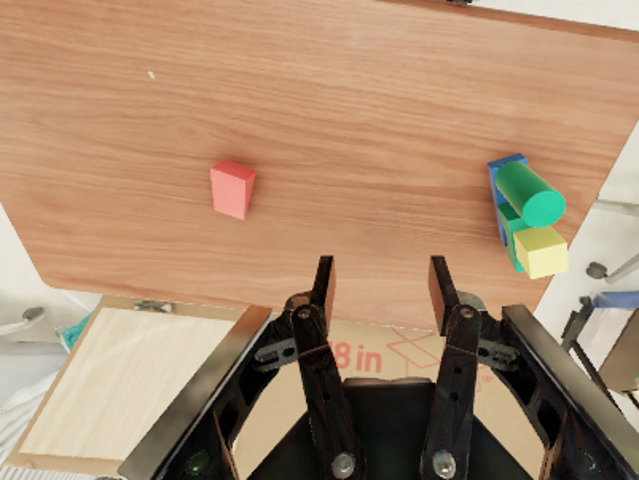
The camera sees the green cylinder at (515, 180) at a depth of 19.8 centimetres.
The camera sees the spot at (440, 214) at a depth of 27.8 centimetres.
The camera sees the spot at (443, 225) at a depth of 28.4 centimetres.
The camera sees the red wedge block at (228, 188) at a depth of 28.9 centimetres.
